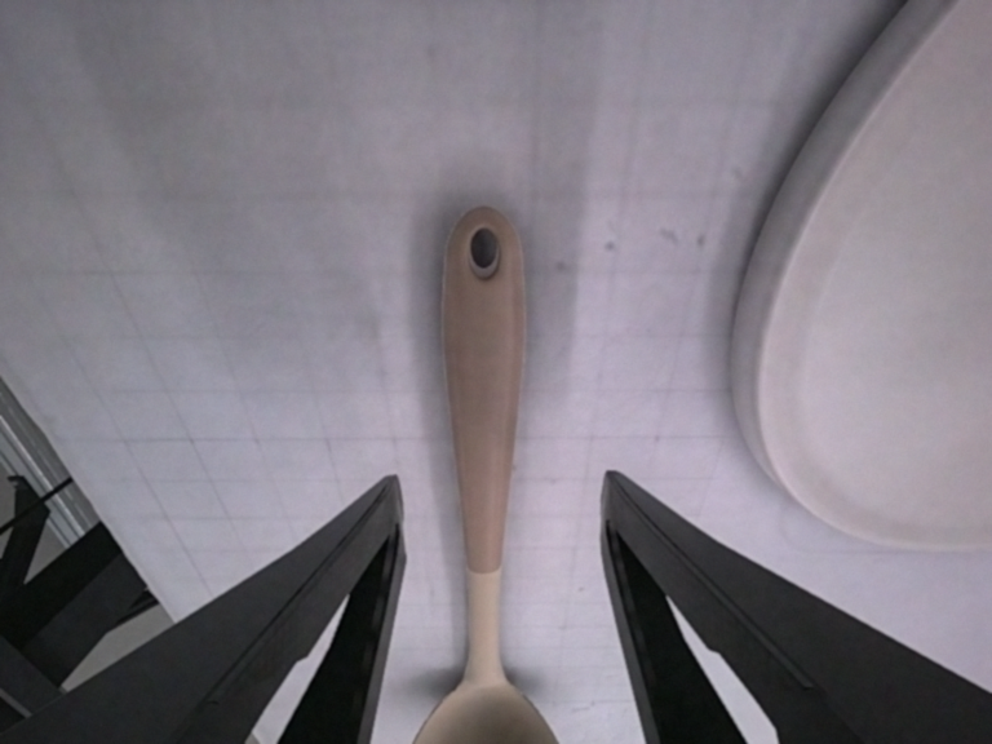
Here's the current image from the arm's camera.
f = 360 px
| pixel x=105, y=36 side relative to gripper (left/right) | left |
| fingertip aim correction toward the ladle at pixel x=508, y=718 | 0 inches right, 8 inches down |
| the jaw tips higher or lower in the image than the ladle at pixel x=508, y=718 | higher |
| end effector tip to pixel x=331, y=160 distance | 4 inches |
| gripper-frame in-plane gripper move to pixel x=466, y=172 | 0 inches left, 3 inches up |
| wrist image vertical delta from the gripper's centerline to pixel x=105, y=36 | 4 inches up |
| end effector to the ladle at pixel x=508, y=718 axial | 1 inch |
